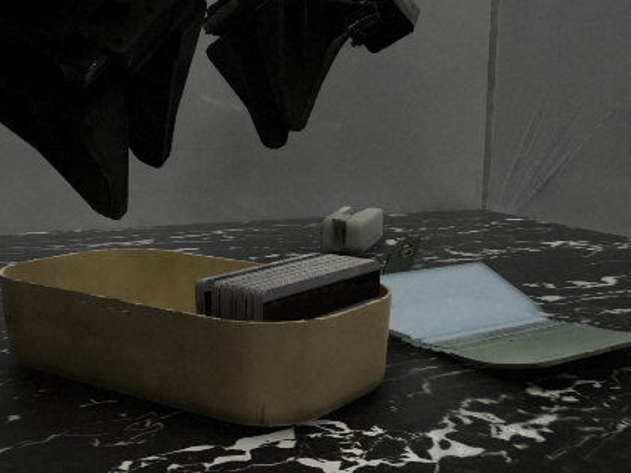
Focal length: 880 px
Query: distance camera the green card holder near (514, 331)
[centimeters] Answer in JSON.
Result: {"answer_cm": 48.3}
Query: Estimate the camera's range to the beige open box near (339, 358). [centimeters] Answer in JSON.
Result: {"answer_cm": 35.1}
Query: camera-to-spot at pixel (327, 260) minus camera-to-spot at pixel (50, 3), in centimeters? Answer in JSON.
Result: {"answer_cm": 10.1}
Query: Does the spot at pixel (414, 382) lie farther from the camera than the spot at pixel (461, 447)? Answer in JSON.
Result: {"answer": true}
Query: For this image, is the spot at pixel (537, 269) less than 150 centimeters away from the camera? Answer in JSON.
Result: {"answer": true}
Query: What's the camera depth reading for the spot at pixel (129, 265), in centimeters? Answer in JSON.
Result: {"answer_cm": 49.1}
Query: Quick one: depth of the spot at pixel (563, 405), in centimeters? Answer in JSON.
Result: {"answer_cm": 37.5}
